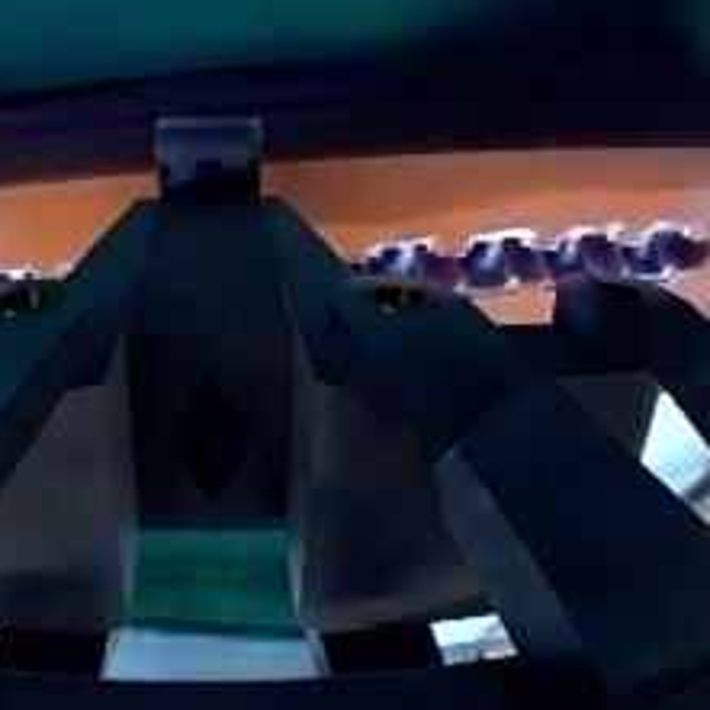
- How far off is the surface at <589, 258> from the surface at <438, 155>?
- about 0.065 meters
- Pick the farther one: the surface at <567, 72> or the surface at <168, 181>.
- the surface at <567, 72>
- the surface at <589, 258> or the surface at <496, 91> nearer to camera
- the surface at <496, 91>
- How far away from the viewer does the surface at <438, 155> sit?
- about 0.133 meters
